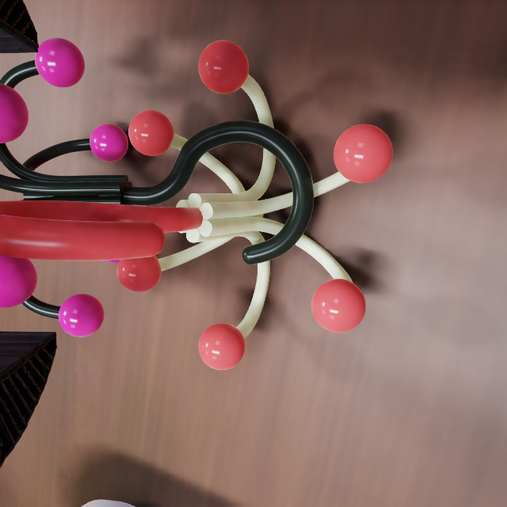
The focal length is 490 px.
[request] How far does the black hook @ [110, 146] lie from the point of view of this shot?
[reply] Roughly 247 millimeters
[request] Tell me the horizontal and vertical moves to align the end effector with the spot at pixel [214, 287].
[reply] Right: 60 millimeters, then down: 46 millimeters
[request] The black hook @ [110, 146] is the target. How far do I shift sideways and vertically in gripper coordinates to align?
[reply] Right: 6 millimeters, then up: 25 millimeters
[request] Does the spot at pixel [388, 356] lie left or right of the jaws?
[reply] Right
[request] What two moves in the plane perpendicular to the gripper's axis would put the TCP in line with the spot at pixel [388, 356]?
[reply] Right: 138 millimeters, then down: 66 millimeters
